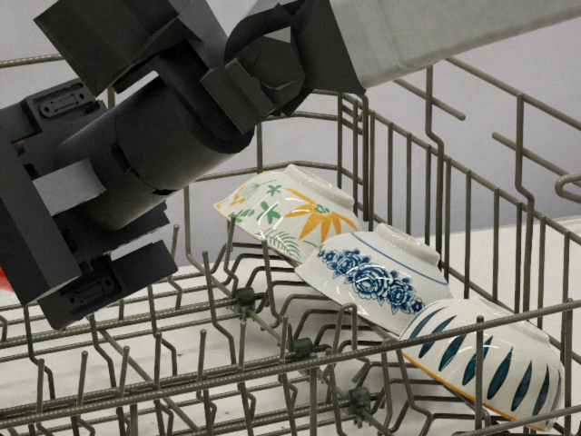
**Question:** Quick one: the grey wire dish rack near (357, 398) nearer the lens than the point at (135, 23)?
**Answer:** no

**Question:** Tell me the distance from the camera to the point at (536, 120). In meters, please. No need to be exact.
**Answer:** 1.9 m

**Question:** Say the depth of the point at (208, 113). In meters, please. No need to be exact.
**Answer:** 1.2 m

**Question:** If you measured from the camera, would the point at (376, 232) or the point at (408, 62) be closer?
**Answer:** the point at (408, 62)

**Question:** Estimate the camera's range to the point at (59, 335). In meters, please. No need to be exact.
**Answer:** 1.6 m

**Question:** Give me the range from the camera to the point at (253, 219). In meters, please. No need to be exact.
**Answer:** 1.6 m

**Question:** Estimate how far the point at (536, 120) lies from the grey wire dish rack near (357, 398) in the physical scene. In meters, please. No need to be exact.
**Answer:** 0.5 m

